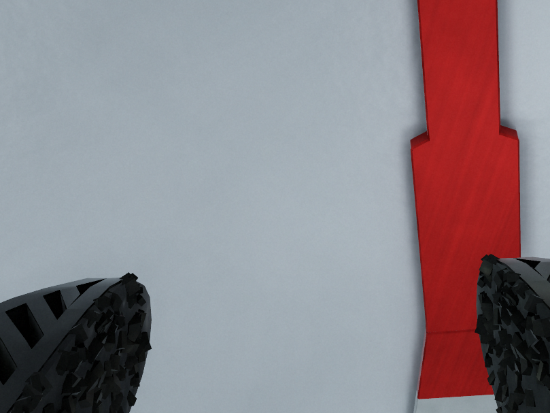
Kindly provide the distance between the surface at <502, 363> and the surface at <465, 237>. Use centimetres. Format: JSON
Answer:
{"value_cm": 10.2}
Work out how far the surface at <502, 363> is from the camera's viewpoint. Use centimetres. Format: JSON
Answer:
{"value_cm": 7.4}
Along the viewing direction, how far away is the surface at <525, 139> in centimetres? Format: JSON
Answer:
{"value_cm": 16.5}
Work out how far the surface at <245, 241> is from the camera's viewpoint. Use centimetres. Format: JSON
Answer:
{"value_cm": 18.2}
